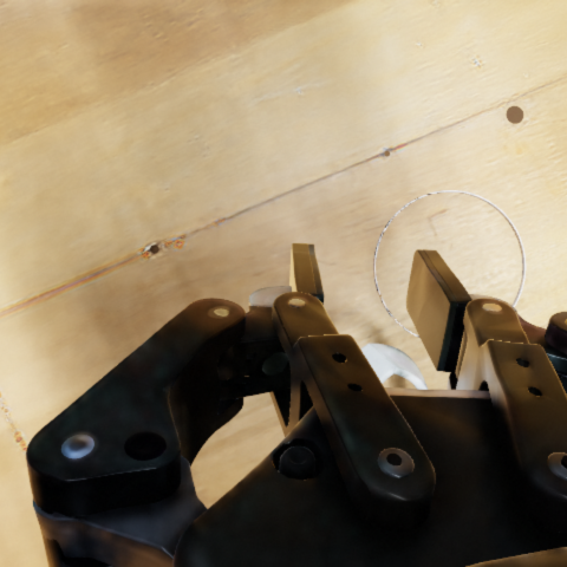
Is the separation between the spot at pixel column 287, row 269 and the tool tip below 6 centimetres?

no

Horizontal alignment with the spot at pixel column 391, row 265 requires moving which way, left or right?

The answer is right.

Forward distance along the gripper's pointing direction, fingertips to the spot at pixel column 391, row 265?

Something like 9.3 centimetres.

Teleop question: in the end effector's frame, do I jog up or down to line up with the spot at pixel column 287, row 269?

Go down.

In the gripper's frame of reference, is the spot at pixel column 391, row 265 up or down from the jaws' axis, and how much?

You'd move 4.0 centimetres down.

